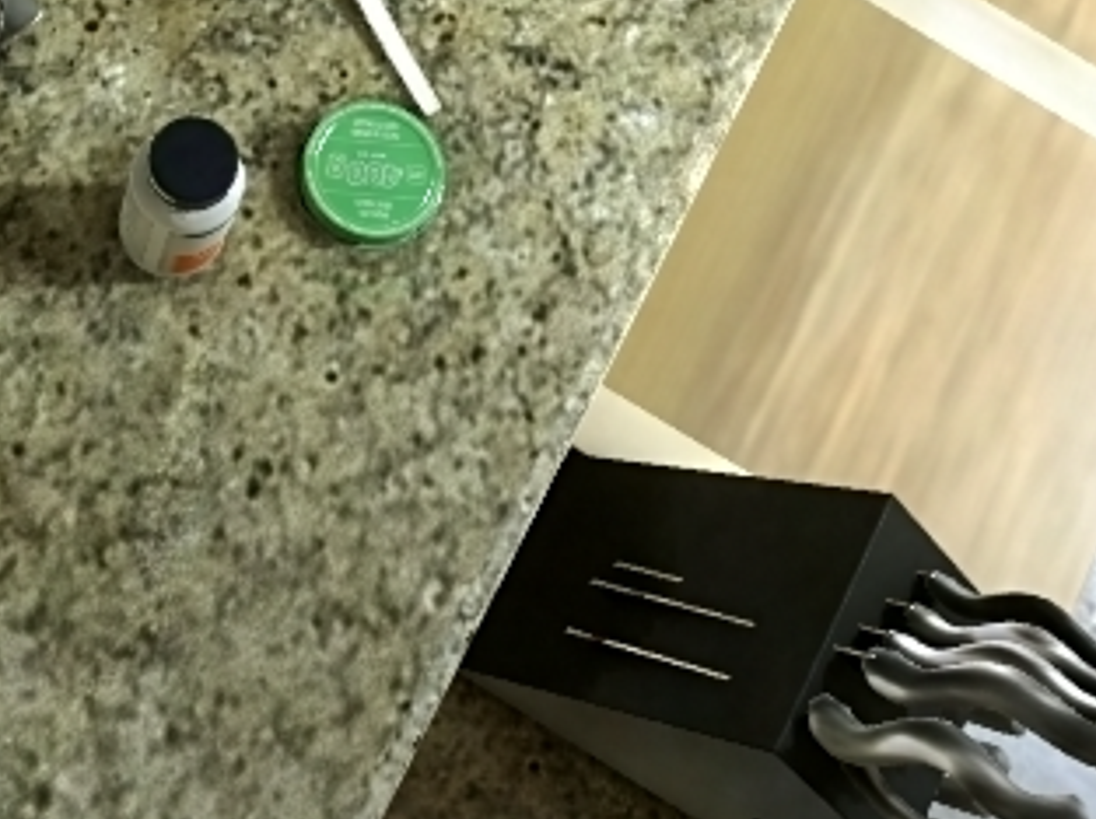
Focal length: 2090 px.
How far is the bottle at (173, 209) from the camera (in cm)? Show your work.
Actual size ≈ 4.8 cm
Edges: (126, 196), (230, 226)
Size in the image = sqrt((230 - 126)^2 + (226 - 196)^2) = 108 px
Distance from the camera = focal length * actual size / size in the image = 2090 * 4.8 / 108 = 92.9 cm
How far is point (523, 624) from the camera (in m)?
1.03
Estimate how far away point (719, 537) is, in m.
0.97
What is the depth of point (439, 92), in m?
1.05
